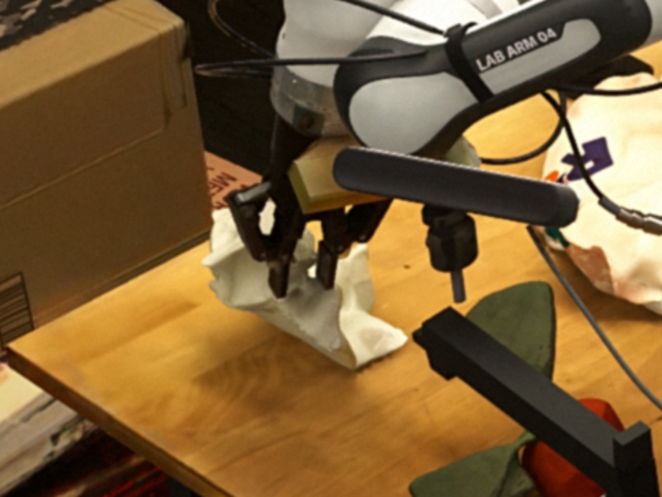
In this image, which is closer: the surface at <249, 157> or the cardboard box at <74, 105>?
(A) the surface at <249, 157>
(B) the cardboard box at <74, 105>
B
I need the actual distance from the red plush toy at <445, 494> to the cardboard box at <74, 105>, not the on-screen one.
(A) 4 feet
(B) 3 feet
B
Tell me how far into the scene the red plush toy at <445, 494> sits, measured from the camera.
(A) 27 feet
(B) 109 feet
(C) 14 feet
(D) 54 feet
C
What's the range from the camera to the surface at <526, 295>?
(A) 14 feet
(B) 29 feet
A
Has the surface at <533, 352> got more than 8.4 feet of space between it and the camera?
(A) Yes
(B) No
A
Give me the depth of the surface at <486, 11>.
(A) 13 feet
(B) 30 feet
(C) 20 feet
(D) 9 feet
A
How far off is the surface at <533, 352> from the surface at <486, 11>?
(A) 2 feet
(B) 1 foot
B
